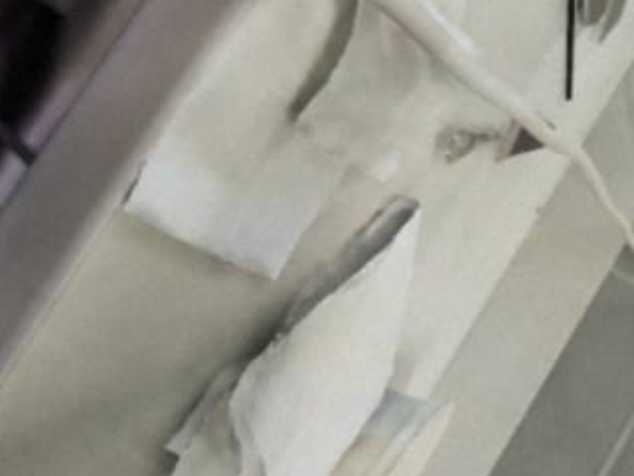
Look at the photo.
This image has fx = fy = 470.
<question>Given pixel [407, 441] and pixel [334, 62], return the one farther from the camera. Reply in plain English.</question>
<answer>Pixel [407, 441] is the more distant one.</answer>
<question>Estimate the extra distance from the camera to pixel [283, 382] compared with pixel [411, 28]. Reply in plain English.</question>
<answer>by 3.4 inches</answer>
<question>Quick one: depth of the white paper towel near [249, 435]? Reply in plain English.</question>
<answer>The white paper towel near [249, 435] sits about 8.1 inches away.</answer>
